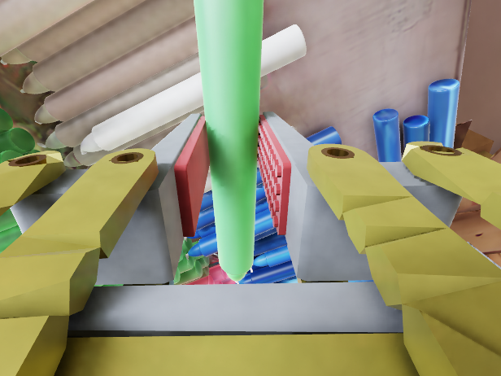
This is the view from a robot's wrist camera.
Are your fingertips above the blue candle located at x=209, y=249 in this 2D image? Yep.
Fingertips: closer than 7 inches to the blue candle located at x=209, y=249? Nope.
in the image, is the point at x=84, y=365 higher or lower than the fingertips Lower.
